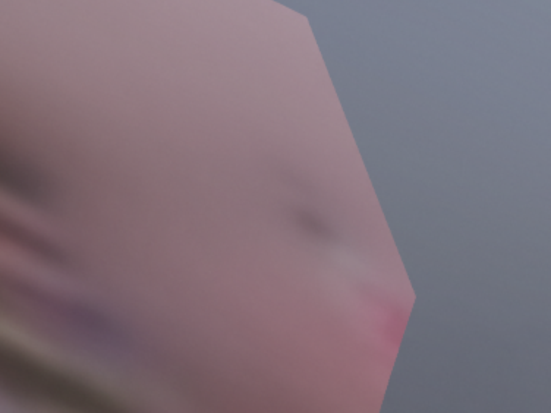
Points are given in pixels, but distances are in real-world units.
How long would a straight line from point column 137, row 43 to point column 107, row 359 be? Approximately 20.8 cm.
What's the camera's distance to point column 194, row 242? Depth: 83.5 cm.
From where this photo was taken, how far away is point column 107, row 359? 76.0 cm or so.
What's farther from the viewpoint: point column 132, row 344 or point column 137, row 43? That's point column 137, row 43.
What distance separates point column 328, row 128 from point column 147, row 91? Roughly 7.3 cm in a straight line.
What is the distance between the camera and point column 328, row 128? 95.4 cm or so.
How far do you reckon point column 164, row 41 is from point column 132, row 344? 20.7 cm
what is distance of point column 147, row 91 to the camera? About 91.4 cm from the camera.
